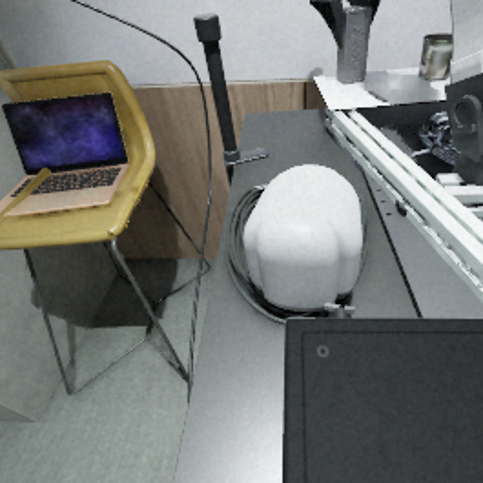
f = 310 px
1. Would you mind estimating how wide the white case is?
It's about 0.100 meters across.
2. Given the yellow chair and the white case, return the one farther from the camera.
The yellow chair is further away.
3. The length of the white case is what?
It comes to about 0.147 meters.
